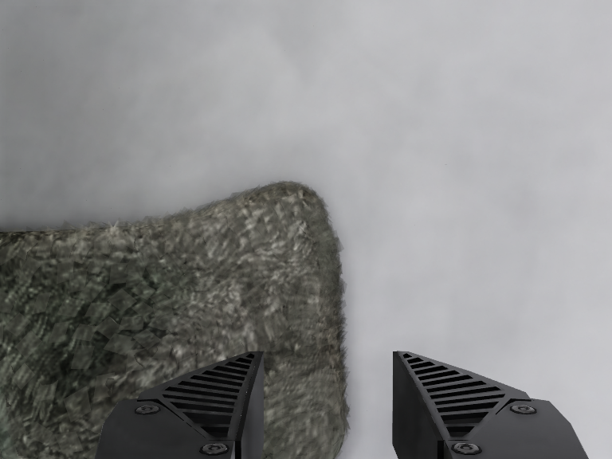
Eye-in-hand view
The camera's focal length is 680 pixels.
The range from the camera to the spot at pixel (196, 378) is 0.170 metres.
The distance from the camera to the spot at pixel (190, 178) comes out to 0.234 metres.
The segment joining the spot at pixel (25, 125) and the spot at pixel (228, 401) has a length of 0.136 metres.
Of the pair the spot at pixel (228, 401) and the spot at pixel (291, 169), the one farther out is the spot at pixel (291, 169).
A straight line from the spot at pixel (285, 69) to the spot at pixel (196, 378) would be 0.112 metres long.
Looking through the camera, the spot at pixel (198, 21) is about 0.230 metres away.
